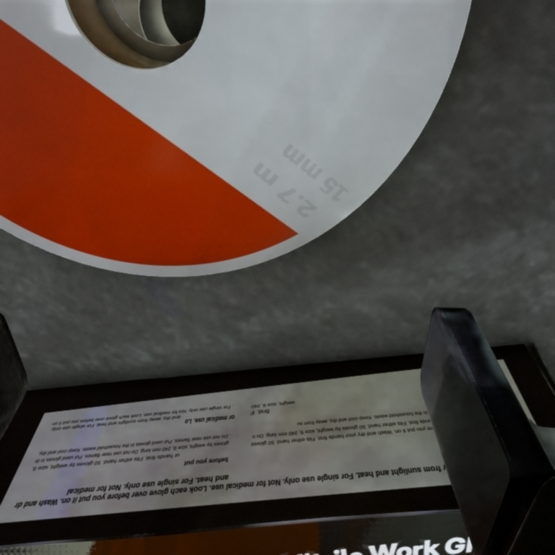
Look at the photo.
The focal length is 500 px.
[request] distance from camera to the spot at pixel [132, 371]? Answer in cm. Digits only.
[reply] 17.8
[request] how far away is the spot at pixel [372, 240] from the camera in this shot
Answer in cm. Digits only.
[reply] 14.7
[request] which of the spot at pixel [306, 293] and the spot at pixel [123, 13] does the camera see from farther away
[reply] spot at pixel [306, 293]
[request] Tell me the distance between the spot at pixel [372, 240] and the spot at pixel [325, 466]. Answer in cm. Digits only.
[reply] 6.6
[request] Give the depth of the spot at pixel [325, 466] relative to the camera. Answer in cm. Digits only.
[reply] 14.2
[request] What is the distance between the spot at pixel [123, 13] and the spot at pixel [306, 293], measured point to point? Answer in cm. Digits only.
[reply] 9.0
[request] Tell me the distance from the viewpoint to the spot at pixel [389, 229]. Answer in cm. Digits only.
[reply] 14.5
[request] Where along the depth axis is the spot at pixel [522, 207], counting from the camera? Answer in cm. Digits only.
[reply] 14.0
